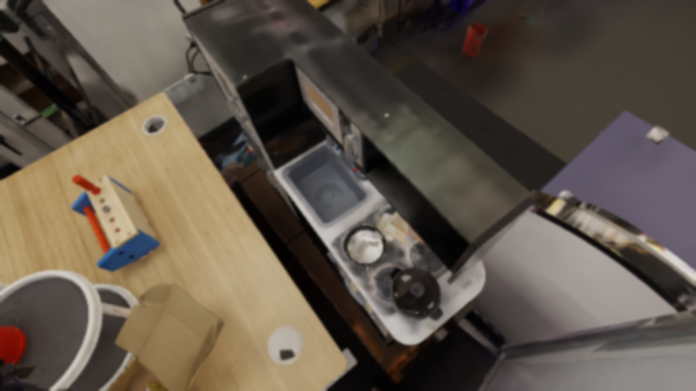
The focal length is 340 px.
Could you tell me whether the dark cookware seen at x=407, y=296 would fit into a gap 200 millimetres wide? Answer yes or no. yes
I want to know how far the brown cardboard box seen at x=169, y=337 is from the camera. about 797 millimetres
What's the as-the-crow-flies distance from the brown cardboard box seen at x=169, y=337 to the toy microwave seen at x=343, y=133? about 636 millimetres
